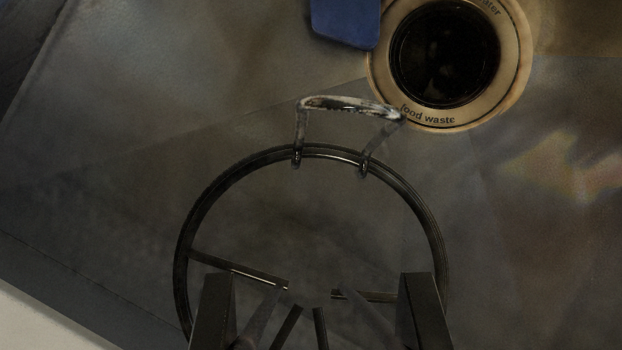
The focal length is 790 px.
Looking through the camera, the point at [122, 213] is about 0.62 metres away.
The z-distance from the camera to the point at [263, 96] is 0.62 metres.
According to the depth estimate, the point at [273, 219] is 0.62 metres from the camera.
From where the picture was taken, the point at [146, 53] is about 0.62 metres away.
